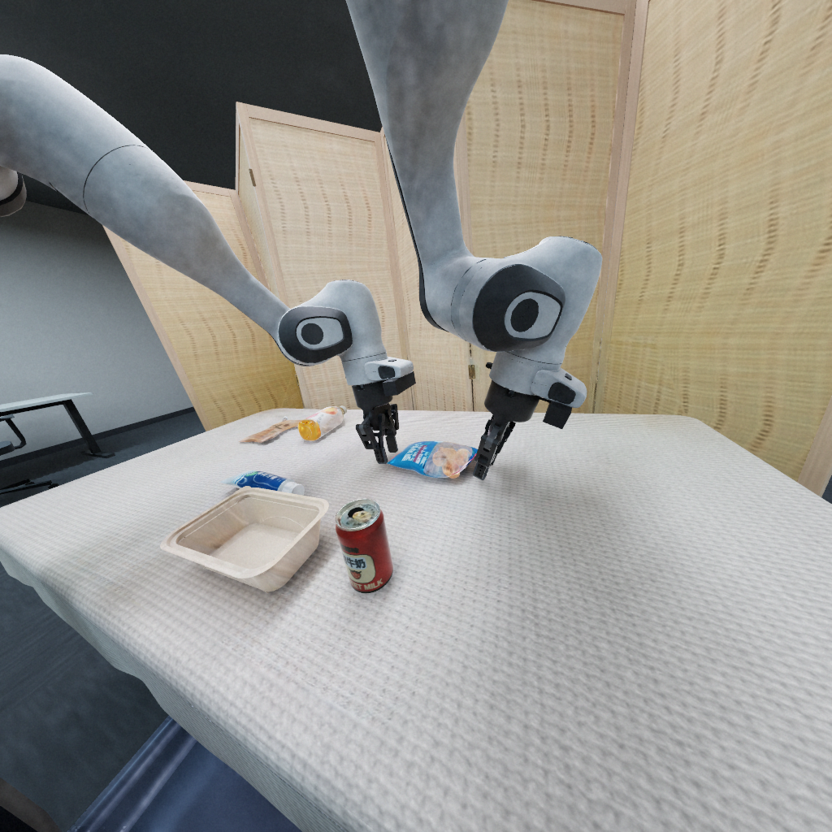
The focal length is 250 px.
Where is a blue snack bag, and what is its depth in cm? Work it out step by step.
Position in the image: (437, 461)
Edge pixels: (392, 457), (471, 460)
Size in pixels = √((471 − 392)² + (460 − 457)²) = 79 px
Real size ≈ 15.6 cm
Depth = focal length × real size ÷ size in pixels = 250 × 15.6 ÷ 79 = 49.4 cm
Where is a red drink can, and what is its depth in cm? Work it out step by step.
Position in the image: (356, 530)
Edge pixels: (354, 500), (376, 590)
Size in pixels = √((376 − 354)² + (590 − 500)²) = 93 px
Real size ≈ 9.9 cm
Depth = focal length × real size ÷ size in pixels = 250 × 9.9 ÷ 93 = 26.6 cm
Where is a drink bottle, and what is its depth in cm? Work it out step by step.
Position in the image: (321, 424)
Edge pixels: (299, 435), (343, 411)
Size in pixels = √((343 − 299)² + (435 − 411)²) = 50 px
Real size ≈ 15.9 cm
Depth = focal length × real size ÷ size in pixels = 250 × 15.9 ÷ 50 = 79.5 cm
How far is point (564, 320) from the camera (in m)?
0.30
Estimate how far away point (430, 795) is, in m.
0.15
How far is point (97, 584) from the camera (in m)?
0.34
